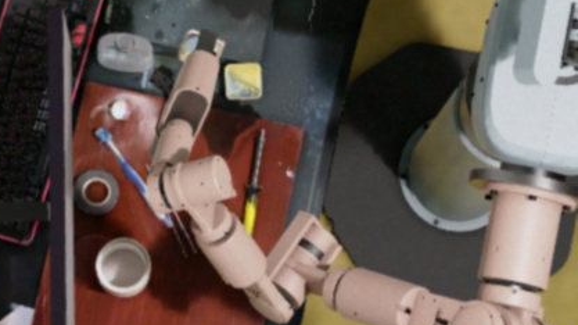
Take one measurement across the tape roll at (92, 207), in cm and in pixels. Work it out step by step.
True size ≈ 7.0 cm
Opposite edges: (96, 169), (96, 215)
Size in the image = 215 - 169 = 46 px
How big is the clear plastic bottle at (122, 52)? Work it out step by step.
True size ≈ 8.5 cm
Opposite edges: (97, 52), (152, 52)
Size in the image = 152 - 97 = 55 px
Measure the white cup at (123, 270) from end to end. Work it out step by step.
True size ≈ 9.0 cm
Opposite edges: (123, 237), (123, 296)
Size in the image = 296 - 237 = 59 px
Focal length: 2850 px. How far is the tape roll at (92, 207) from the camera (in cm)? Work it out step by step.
Distance from the camera = focal length × true size / size in the image = 2850 × 7.0 / 46 = 433.7 cm
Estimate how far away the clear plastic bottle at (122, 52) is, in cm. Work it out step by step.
Distance from the camera = focal length × true size / size in the image = 2850 × 8.5 / 55 = 440.5 cm
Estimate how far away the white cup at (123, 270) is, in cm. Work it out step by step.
Distance from the camera = focal length × true size / size in the image = 2850 × 9.0 / 59 = 434.7 cm
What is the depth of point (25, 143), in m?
4.401
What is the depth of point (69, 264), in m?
4.124
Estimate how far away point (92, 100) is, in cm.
442.5
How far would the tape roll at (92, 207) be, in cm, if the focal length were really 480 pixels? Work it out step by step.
Distance from the camera = focal length × true size / size in the image = 480 × 7.0 / 46 = 73.0 cm
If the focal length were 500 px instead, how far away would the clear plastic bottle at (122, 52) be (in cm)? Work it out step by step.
Distance from the camera = focal length × true size / size in the image = 500 × 8.5 / 55 = 77.3 cm
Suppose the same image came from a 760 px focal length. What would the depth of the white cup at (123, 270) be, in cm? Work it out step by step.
Distance from the camera = focal length × true size / size in the image = 760 × 9.0 / 59 = 115.9 cm
